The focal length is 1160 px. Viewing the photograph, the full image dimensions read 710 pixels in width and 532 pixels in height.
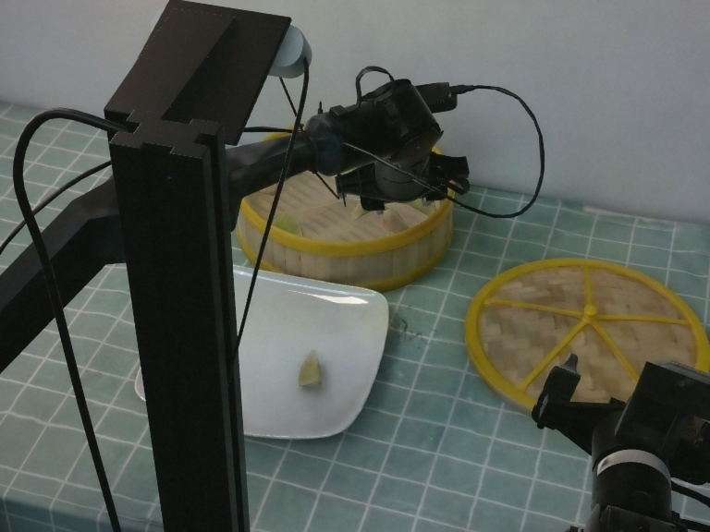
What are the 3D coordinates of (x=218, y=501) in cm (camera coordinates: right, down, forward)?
(-8.0, 13.8, 67.4)

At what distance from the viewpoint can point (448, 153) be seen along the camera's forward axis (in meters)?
1.455

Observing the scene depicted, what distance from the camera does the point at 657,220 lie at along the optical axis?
1.421 m

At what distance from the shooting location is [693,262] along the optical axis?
4.428 ft

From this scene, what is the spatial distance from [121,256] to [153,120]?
418 mm

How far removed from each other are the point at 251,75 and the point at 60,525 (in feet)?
2.059

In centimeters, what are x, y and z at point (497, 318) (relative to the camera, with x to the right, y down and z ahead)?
(15.4, 5.6, 124.5)

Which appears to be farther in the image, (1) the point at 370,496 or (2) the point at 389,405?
(2) the point at 389,405

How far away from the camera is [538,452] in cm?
112.8

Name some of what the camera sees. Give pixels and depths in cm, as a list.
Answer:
- black cable (282, 180): 58.9 cm
- dumpling (399, 225): 133.5 cm

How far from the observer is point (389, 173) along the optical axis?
1165 millimetres

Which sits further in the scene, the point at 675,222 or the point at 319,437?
the point at 675,222

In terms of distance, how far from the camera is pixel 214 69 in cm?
60.2

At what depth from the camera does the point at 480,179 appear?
4.812 feet

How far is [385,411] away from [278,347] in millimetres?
138

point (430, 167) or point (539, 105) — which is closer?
point (430, 167)

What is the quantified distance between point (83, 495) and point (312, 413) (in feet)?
0.765

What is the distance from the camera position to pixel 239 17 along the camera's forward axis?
2.060 ft
